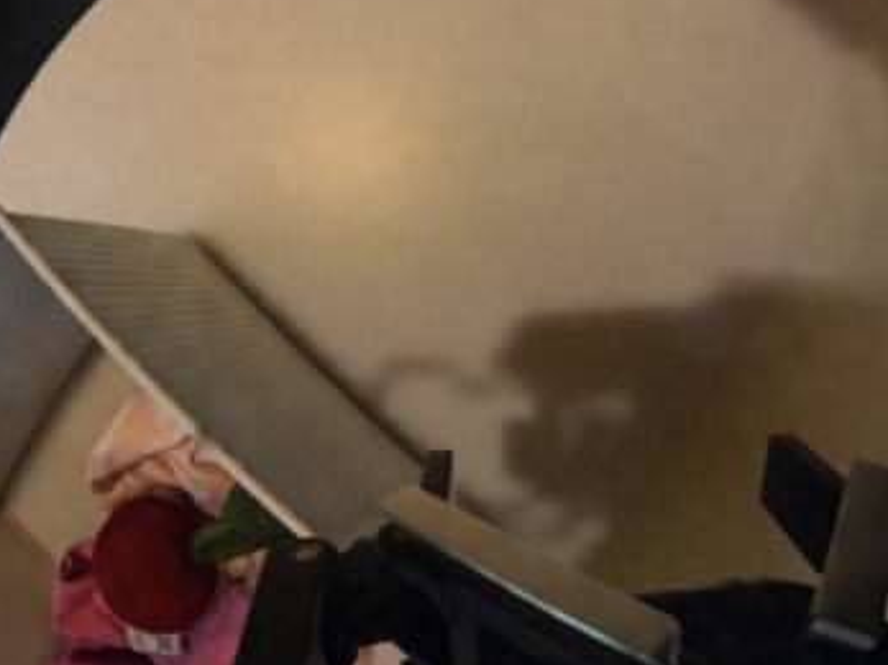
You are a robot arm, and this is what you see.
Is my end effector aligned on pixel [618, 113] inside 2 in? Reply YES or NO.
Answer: NO
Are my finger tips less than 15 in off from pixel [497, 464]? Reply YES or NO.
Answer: YES
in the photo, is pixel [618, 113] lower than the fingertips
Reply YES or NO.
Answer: NO
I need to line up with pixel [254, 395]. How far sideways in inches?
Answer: 5.2 in left
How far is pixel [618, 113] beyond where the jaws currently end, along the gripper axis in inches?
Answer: Around 7.3 in
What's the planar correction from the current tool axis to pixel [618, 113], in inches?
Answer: 1.6 in right / 4.6 in up
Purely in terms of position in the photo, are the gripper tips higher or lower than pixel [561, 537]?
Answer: Higher
